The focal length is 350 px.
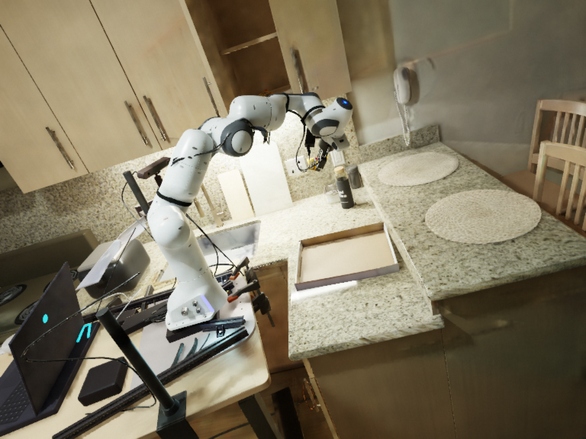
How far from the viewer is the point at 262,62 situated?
5.984 feet

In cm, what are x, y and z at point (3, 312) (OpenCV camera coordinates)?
(-164.8, 53.2, 200.0)

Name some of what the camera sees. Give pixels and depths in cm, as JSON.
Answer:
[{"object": "round placemat", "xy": [494, 222], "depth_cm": 123.2}, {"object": "chair", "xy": [524, 179], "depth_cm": 198.6}, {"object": "cabinet door", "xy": [58, 68], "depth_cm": 153.7}, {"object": "shallow open box", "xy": [316, 262], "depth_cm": 154.3}]

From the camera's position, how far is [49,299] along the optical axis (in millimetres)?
1159

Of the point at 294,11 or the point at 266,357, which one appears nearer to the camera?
the point at 294,11

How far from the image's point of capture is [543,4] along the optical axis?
5.688ft

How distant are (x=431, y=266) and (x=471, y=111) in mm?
1250

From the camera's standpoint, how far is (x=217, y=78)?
4.425ft

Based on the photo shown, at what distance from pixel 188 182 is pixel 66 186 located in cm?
150.4

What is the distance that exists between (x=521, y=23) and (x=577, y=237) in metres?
1.296

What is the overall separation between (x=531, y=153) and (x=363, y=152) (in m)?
0.958

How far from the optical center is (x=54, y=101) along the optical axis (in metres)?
1.600

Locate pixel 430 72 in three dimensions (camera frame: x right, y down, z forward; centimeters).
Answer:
(73.2, -78.5, 186.8)

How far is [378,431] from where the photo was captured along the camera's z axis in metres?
1.390

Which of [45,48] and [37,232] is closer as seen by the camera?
[45,48]

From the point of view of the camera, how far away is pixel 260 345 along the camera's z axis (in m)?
1.073

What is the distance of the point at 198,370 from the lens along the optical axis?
1.058 meters

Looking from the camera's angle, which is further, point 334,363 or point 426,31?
point 426,31
